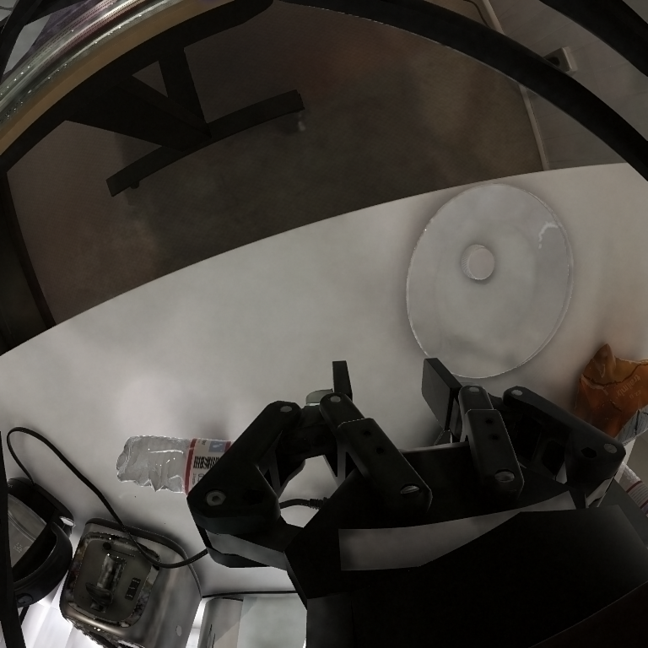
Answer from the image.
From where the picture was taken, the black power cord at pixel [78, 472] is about 331 millimetres away.
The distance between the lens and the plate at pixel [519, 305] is 269 millimetres.
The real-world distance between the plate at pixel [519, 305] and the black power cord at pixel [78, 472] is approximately 570 millimetres.
